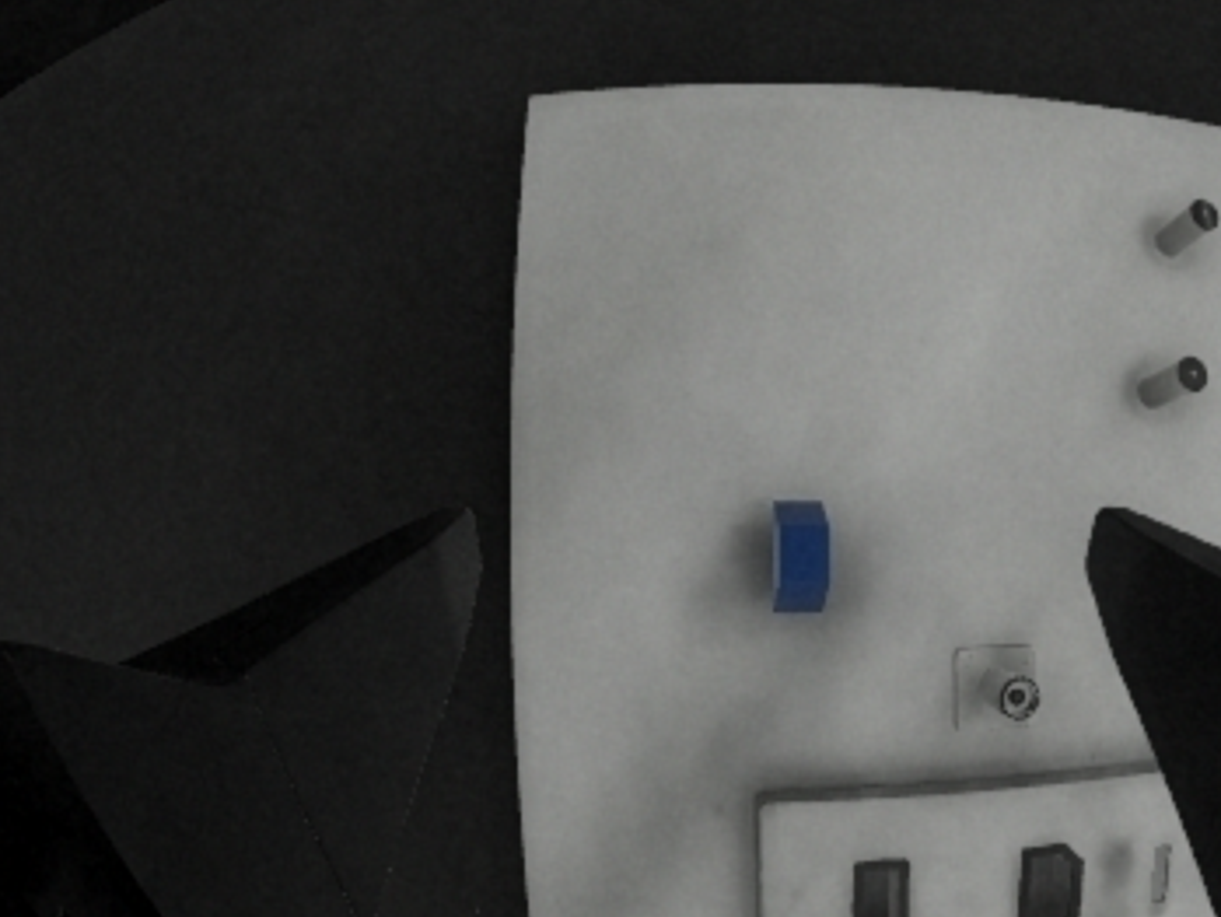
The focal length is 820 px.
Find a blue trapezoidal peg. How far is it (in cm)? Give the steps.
Location: (792, 547)
Opposite edges: (801, 500), (801, 611)
Size in pixels = 611 - 500 = 111 px
Real size ≈ 2.0 cm
Distance = focal length · real size / size in pixels = 820 · 2.0 / 111 = 14.8 cm
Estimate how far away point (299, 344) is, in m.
0.178
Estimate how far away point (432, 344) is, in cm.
17.8
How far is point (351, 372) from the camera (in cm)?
17.7
